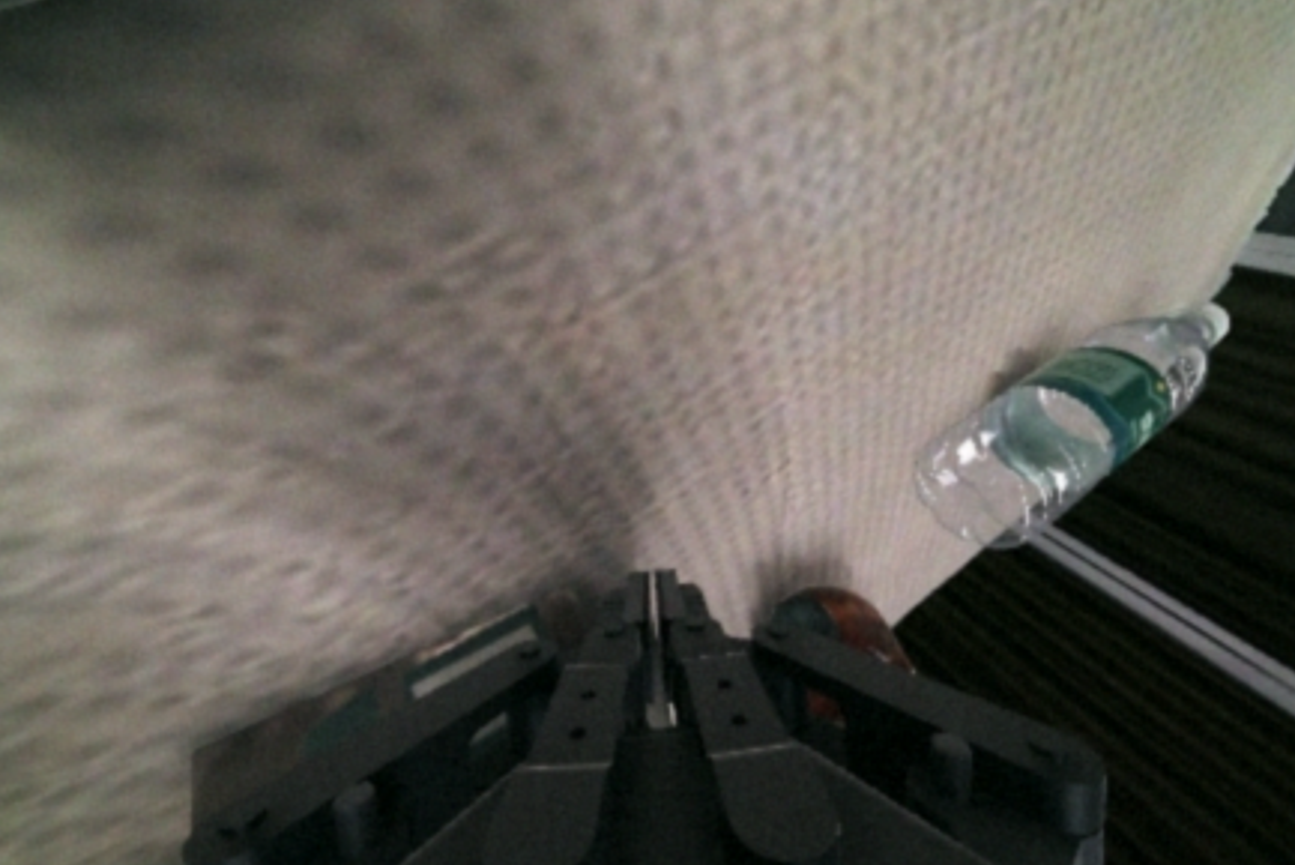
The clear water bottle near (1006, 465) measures 62 millimetres across.
